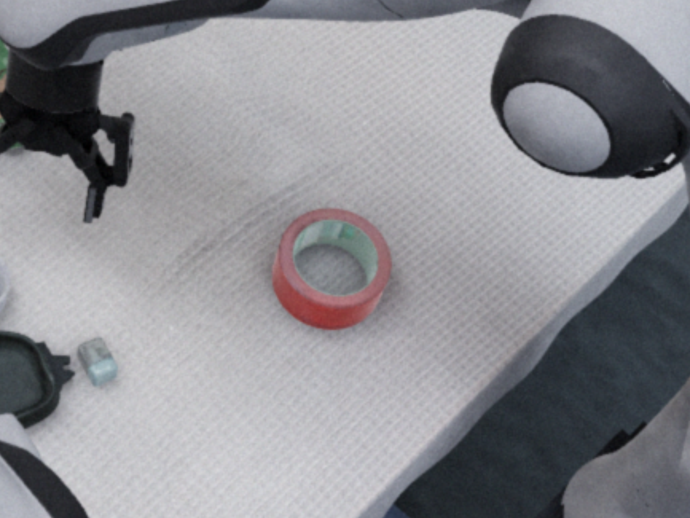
Input: In three-dimensional space, how far apart are pixel (x=673, y=212) and pixel (x=405, y=458) in cm? A rough figure will do. Say it as you would aloud.
Output: Forty-eight centimetres
Input: what depth is the red tape roll at (x=373, y=263) at
(in cm) A rough figure will do. Say it as you would aloud.
Output: One hundred thirty-nine centimetres
Input: Which is closer to where the photo was taken from, pixel (x=405, y=458) or pixel (x=673, y=212)?
Output: Pixel (x=405, y=458)
